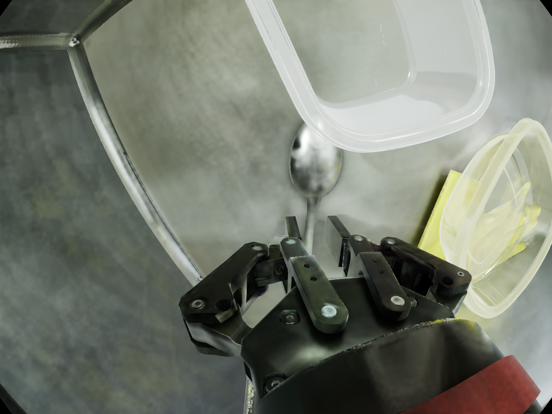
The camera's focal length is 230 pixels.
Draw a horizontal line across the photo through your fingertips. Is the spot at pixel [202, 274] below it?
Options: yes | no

yes

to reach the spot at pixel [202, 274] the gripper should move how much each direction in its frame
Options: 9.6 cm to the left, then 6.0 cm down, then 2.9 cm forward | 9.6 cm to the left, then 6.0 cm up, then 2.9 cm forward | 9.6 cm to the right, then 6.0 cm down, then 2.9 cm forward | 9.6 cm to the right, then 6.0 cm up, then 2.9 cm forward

9.6 cm to the left, then 6.0 cm down, then 2.9 cm forward

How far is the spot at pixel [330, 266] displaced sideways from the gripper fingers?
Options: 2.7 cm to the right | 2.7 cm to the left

2.7 cm to the right

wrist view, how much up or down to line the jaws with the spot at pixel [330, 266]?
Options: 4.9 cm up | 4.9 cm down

4.9 cm down

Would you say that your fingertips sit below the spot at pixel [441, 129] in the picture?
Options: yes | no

yes

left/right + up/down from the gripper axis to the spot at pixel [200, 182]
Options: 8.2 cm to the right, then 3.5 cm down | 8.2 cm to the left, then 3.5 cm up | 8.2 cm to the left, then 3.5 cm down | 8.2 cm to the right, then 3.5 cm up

8.2 cm to the left, then 3.5 cm up

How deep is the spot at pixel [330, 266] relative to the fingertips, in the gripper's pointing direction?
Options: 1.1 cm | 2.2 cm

2.2 cm

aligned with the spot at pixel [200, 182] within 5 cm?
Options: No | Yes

No

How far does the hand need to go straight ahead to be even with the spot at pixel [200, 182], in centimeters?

1.4 cm

